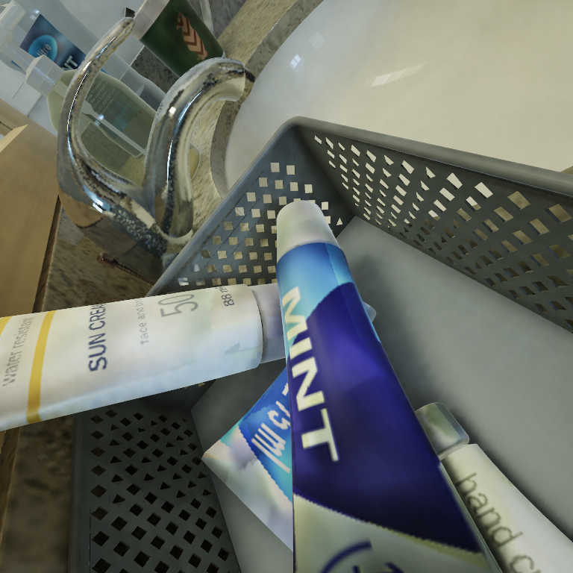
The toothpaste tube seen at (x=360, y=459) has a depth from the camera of 7.9 cm.
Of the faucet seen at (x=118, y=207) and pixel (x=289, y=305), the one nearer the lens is pixel (x=289, y=305).
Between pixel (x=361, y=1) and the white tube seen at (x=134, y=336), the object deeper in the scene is pixel (x=361, y=1).
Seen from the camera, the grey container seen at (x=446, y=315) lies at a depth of 11.7 cm.
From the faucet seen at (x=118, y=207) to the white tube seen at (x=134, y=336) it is 13.3 cm.
